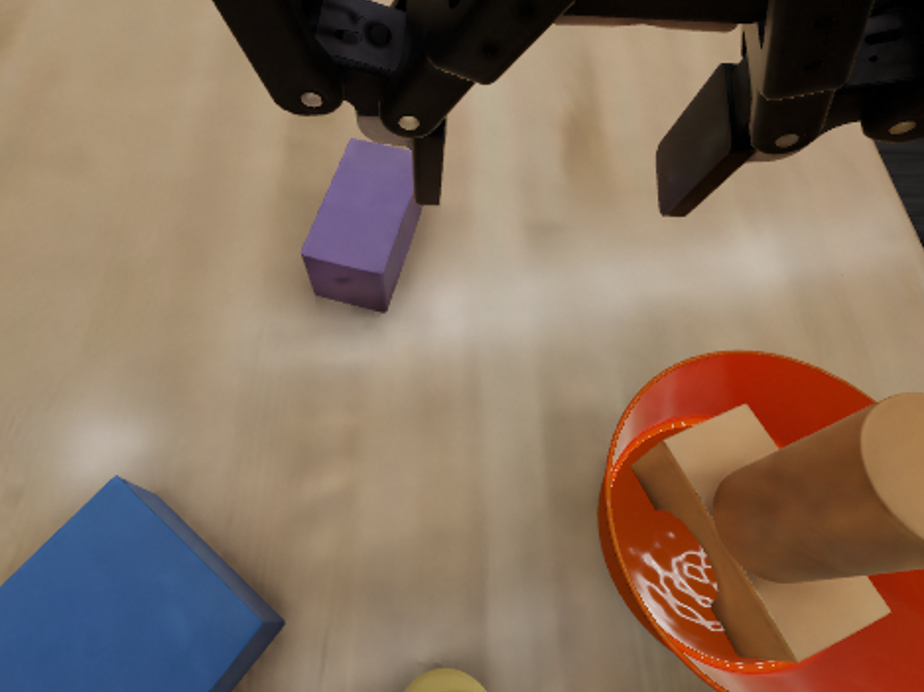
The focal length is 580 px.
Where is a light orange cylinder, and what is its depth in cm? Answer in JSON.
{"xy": [899, 452], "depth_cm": 13.5}
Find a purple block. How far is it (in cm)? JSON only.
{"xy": [349, 243], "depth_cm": 25.6}
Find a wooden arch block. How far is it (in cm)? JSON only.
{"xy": [775, 612], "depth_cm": 18.7}
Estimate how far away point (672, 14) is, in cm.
8.9
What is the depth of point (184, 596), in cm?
18.9
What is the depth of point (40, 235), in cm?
30.0
